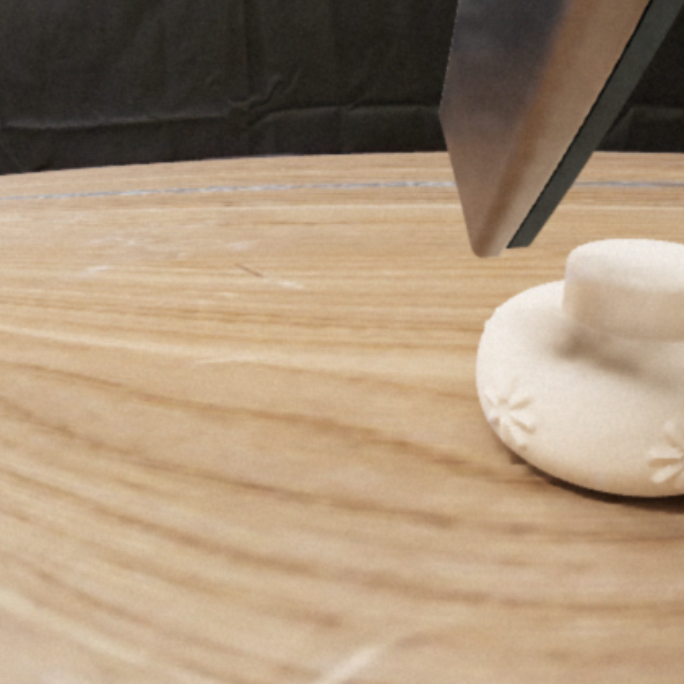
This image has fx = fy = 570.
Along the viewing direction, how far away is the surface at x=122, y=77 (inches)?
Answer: 24.6 inches.
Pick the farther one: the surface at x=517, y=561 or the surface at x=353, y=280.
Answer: The surface at x=353, y=280.
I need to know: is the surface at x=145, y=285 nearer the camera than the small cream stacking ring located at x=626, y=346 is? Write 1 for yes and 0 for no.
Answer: 0
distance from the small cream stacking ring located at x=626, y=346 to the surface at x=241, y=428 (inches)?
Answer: 2.3 inches.
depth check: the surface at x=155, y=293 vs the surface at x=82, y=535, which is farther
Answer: The surface at x=155, y=293.
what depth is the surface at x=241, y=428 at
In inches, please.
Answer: 3.6 inches.
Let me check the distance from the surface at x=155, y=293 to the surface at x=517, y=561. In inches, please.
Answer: 5.1 inches.
